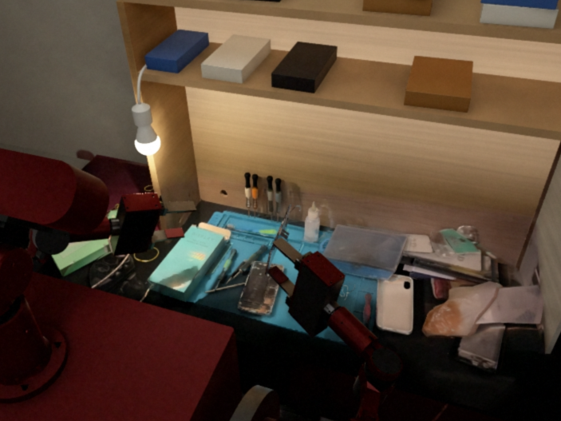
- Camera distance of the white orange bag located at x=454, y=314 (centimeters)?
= 116.5
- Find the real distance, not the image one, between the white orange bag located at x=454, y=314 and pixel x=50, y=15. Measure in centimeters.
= 128.6
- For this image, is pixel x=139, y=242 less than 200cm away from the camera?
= yes
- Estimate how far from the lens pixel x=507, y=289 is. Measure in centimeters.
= 120.9
